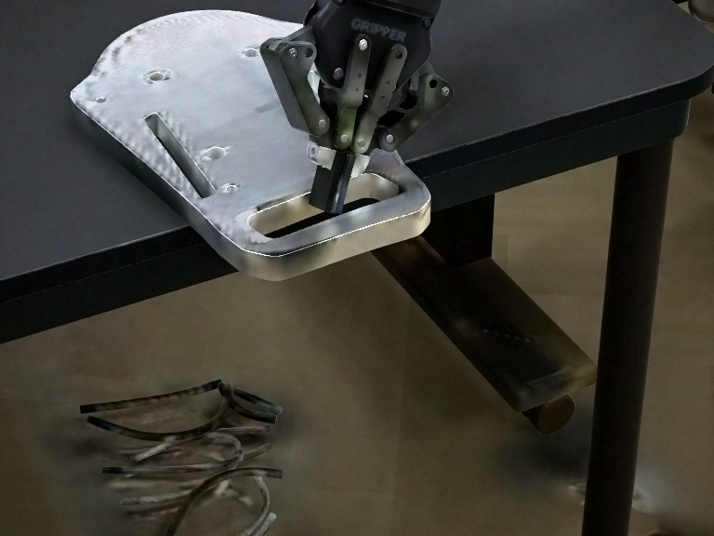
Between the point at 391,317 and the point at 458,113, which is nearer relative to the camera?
the point at 458,113

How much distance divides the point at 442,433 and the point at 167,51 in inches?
35.13

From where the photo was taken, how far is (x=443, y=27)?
49.44 inches

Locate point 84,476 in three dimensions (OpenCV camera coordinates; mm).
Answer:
(-301, 231, 1937)

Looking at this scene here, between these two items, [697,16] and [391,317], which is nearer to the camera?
[391,317]

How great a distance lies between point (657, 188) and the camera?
1.327m

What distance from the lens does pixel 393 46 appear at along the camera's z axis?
3.401 ft

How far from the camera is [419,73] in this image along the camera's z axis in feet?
3.496

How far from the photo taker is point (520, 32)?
4.102ft

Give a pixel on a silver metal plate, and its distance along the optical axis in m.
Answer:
(236,103), 1.143 m

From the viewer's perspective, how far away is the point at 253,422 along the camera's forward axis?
2005 millimetres

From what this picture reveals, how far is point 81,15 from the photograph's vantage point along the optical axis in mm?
1271

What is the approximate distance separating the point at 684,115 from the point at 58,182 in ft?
1.477

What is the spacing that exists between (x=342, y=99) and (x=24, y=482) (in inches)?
40.27

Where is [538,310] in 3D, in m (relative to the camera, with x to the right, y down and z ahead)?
(0.209, 0.049, 2.012)

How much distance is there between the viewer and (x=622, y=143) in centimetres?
123.4

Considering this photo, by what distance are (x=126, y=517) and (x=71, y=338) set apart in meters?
0.315

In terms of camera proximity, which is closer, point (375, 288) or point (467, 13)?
point (467, 13)
